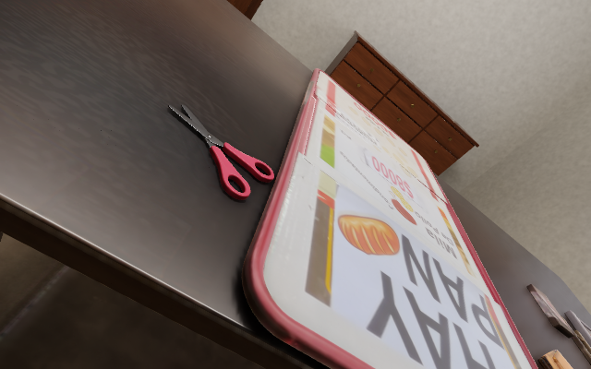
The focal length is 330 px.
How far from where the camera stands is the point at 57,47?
0.294 metres

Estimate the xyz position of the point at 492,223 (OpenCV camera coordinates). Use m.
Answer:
(0.671, 0.133, 1.108)

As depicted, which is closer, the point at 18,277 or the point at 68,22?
the point at 68,22

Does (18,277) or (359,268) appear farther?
(18,277)

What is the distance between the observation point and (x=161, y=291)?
8.38 inches

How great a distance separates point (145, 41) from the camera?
41.1 cm

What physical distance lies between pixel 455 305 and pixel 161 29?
21.87 inches

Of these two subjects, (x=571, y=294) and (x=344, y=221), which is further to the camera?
(x=571, y=294)

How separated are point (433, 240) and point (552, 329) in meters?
0.399

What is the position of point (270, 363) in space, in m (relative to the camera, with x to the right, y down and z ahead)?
(-0.024, 0.170, 0.309)

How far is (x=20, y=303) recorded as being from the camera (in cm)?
78.6

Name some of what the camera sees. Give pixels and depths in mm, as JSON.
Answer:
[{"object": "pink handled scissors", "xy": [226, 172], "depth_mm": 315}, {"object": "red framed sign board", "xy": [379, 239], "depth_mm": 412}]

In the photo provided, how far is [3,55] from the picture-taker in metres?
0.247

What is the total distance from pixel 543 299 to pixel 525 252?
447 millimetres

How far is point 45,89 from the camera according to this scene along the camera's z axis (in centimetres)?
25.1

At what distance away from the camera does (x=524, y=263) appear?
991mm

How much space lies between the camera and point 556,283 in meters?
1.096

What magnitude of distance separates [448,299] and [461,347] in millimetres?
74
